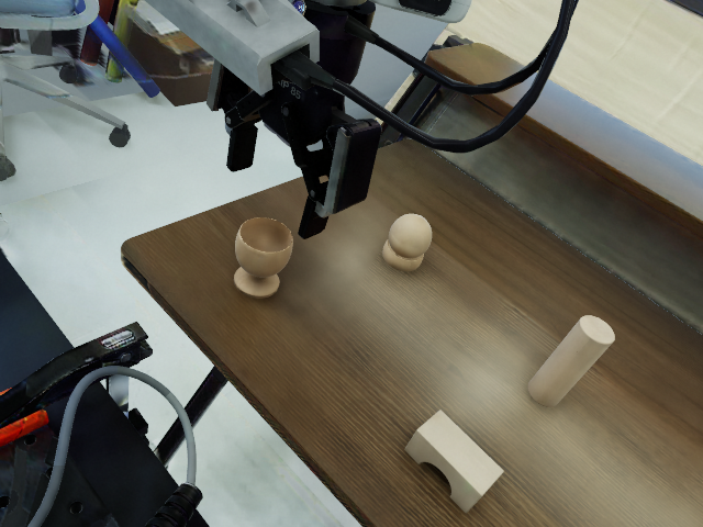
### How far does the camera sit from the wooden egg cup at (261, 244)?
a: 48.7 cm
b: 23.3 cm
a: 48.7 cm

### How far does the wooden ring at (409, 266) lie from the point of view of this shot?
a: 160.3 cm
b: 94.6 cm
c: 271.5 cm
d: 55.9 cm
d: 55.9 cm

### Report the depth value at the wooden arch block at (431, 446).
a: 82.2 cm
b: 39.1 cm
b: 39.1 cm

